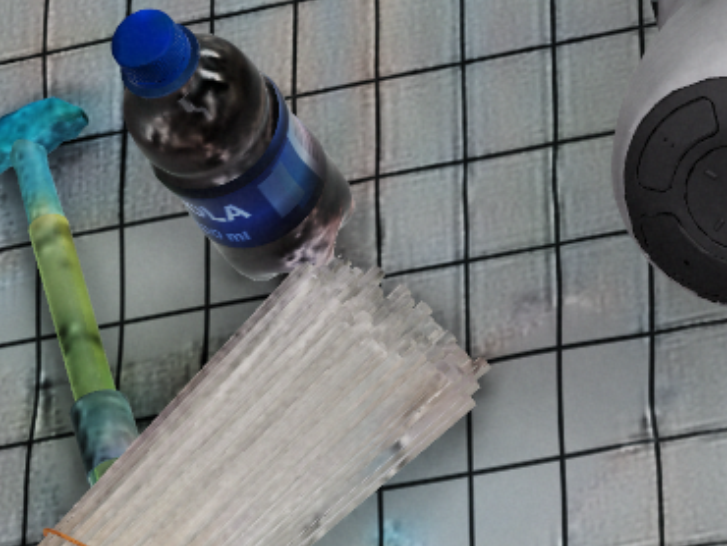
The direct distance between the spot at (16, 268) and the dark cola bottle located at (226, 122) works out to 0.19 m.
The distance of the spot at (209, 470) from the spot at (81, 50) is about 0.27 m.
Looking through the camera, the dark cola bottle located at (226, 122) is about 1.47 m away.
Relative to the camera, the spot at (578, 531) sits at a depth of 1.48 m.
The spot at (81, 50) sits 1.67 m from the camera.
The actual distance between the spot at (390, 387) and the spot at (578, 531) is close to 0.09 m.
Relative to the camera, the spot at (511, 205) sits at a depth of 1.56 m.
